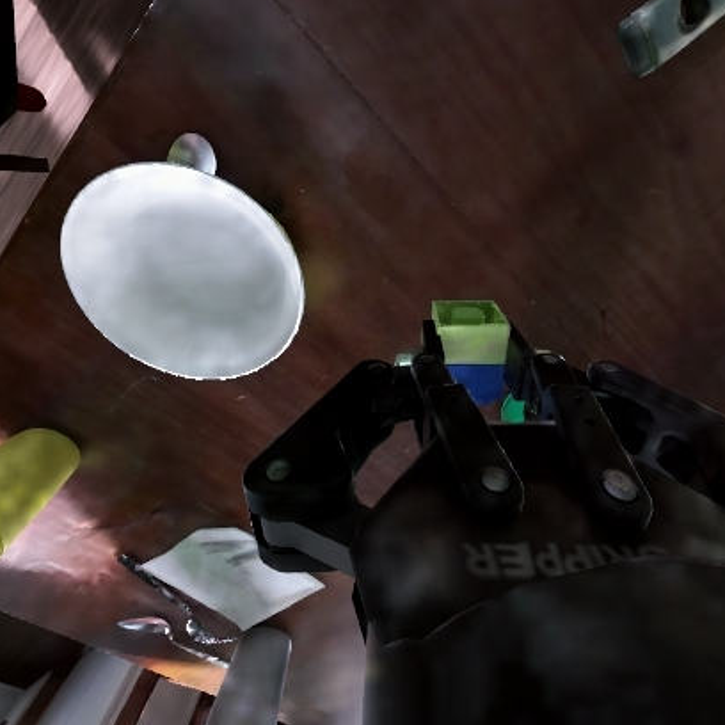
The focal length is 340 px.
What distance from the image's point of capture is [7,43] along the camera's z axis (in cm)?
26.9

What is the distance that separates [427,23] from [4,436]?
51.3 cm

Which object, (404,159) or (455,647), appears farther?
(404,159)

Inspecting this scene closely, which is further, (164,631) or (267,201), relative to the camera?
(164,631)

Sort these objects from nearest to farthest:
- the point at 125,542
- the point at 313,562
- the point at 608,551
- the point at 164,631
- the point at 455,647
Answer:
the point at 455,647
the point at 608,551
the point at 313,562
the point at 125,542
the point at 164,631

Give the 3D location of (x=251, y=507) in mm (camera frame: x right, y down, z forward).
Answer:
(-22, 29, 86)

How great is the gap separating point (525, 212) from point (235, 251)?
0.678 ft

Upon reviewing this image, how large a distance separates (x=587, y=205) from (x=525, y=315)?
95mm

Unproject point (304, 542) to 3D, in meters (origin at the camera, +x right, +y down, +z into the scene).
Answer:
(-0.010, 0.037, 0.086)

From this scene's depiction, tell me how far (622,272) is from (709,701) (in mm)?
292

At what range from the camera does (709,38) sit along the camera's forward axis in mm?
149

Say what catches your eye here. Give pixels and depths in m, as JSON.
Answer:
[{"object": "white dish", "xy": [164, 279], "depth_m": 0.251}, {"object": "white napkin", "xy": [205, 555], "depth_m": 0.474}]

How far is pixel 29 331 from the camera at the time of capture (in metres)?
0.331

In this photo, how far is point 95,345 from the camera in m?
0.331

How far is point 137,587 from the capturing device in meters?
0.526

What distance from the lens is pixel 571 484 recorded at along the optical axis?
0.075m

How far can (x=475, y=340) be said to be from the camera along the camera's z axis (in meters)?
0.142

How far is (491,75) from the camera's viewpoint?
17.9cm
